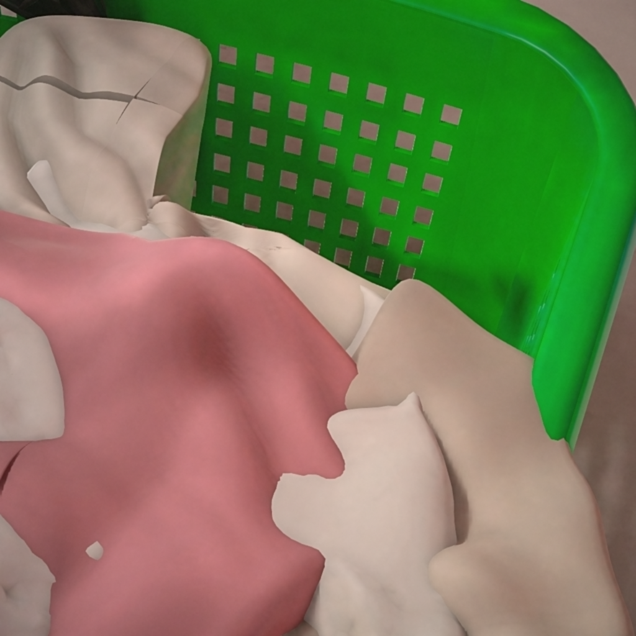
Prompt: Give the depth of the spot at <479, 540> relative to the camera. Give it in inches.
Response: The spot at <479, 540> sits about 20.8 inches away.

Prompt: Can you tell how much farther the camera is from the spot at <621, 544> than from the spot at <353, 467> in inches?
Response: Looks like 5.0 inches.

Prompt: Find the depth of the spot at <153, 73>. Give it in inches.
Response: Estimated at 24.7 inches.

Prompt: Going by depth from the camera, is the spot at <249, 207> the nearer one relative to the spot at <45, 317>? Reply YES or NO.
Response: NO

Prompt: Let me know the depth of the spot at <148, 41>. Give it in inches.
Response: Its depth is about 25.2 inches.

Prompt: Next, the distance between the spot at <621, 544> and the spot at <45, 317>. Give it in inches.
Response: Around 7.7 inches.

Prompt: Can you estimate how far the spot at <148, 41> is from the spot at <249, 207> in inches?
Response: About 4.1 inches, straight-line.

